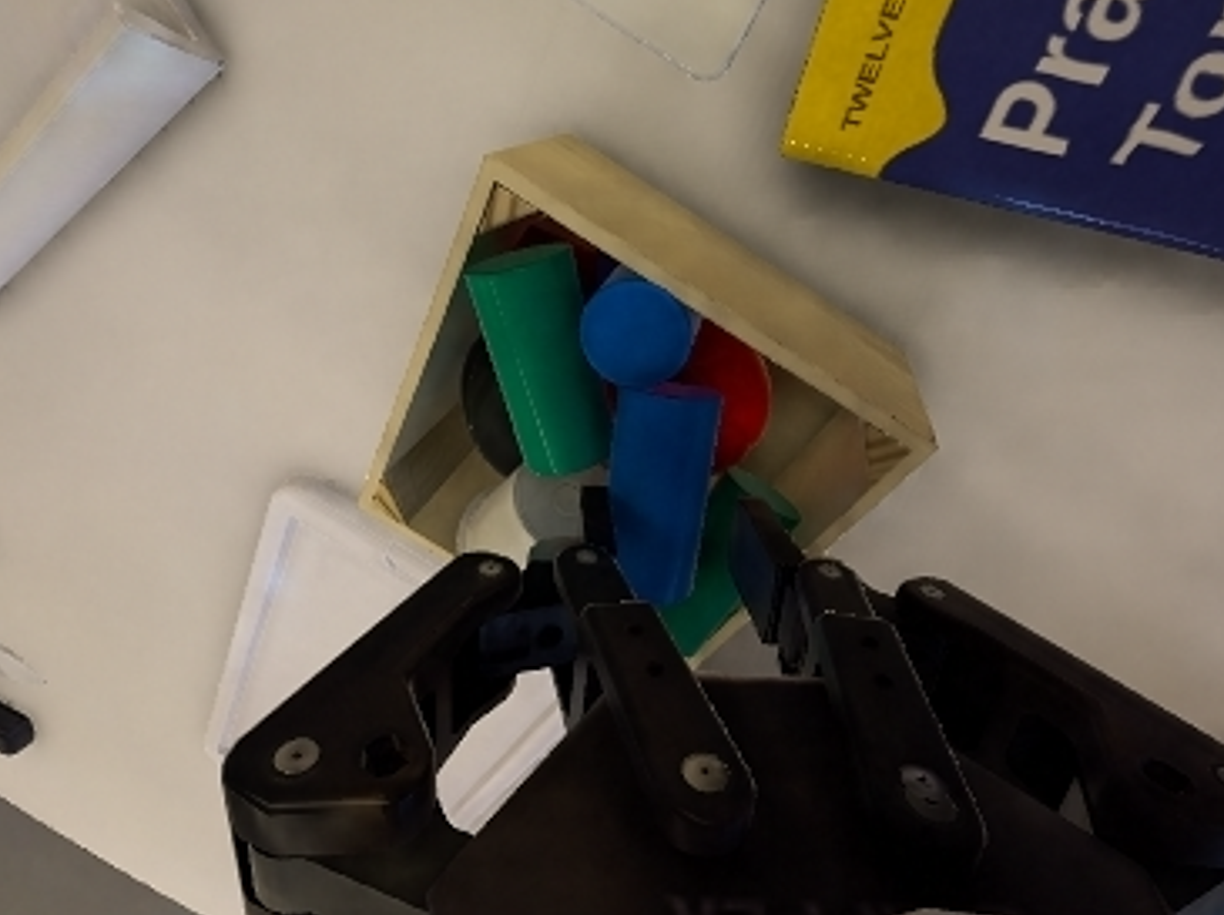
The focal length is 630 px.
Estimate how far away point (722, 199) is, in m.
0.20
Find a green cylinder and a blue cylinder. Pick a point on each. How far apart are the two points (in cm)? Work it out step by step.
Green cylinder: pixel (571, 407), depth ~ 17.3 cm
Blue cylinder: pixel (648, 343), depth ~ 16.2 cm
Difference across the image ~ 2.6 cm
Depth difference = 17.3 - 16.2 = 1.1 cm
Straight-line distance = sqrt(difference across the image**2 + depth difference**2) = sqrt(2.6**2 + 1.1**2) = 2.8 cm
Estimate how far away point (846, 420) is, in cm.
20.8
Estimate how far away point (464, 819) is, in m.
0.43
